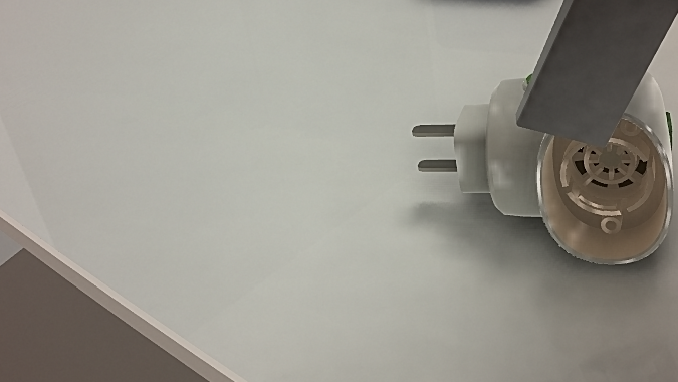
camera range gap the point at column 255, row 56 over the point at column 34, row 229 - 67 mm
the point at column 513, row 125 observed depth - 326 mm
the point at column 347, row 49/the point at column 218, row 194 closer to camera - the point at column 218, row 194
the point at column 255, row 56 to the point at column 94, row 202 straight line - 98 mm
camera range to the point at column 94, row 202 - 394 mm
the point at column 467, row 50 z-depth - 433 mm
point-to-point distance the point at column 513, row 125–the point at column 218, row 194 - 113 mm
